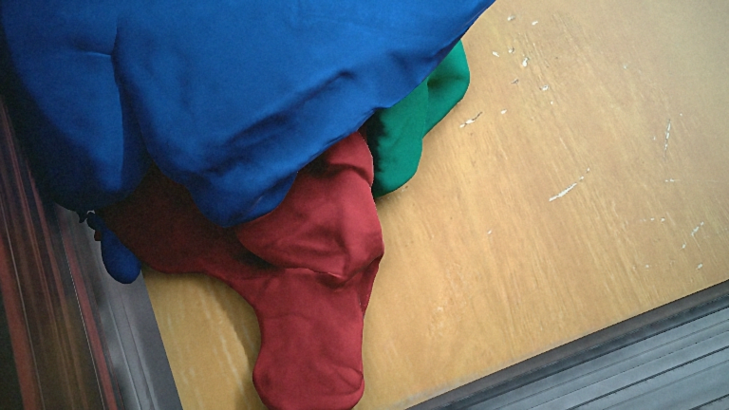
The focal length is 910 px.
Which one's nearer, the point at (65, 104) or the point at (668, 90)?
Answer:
the point at (65, 104)
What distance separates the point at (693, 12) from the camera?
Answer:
67.0 cm
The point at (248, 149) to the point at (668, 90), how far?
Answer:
30.9 cm
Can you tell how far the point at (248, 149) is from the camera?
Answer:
55.4 cm
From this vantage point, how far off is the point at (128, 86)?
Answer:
55.0 cm
